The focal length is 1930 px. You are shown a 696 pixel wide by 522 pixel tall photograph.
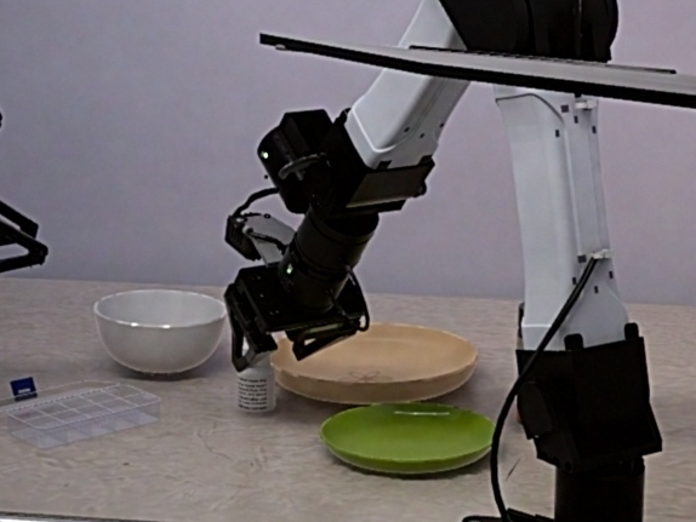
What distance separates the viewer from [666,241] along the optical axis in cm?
213.1

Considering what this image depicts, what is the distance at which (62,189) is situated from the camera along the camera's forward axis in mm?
2249

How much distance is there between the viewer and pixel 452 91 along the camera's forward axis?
1.440 m

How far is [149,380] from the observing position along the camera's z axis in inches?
72.07

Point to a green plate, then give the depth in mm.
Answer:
(411,449), 1625 mm

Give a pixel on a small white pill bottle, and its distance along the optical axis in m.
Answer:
[255,399], 1.725 m

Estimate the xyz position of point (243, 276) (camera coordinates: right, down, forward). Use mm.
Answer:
(-89, 13, 1633)

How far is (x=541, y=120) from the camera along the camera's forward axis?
1311 millimetres

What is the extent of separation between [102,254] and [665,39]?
2.285 feet

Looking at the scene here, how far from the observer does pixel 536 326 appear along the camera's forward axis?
1334mm

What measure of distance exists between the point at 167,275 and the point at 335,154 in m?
0.774

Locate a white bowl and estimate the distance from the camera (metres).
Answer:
(190, 327), 1.798 metres

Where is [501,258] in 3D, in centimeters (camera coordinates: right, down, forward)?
(17.3, -0.3, 217.1)

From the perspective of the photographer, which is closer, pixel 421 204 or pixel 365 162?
pixel 365 162

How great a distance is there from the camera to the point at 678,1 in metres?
2.063

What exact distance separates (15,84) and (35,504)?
32.59 inches

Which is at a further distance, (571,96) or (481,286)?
(481,286)

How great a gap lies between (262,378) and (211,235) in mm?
531

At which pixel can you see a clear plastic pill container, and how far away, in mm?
(81, 422), 1652 mm

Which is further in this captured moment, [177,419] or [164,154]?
[164,154]

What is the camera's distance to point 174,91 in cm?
219.4
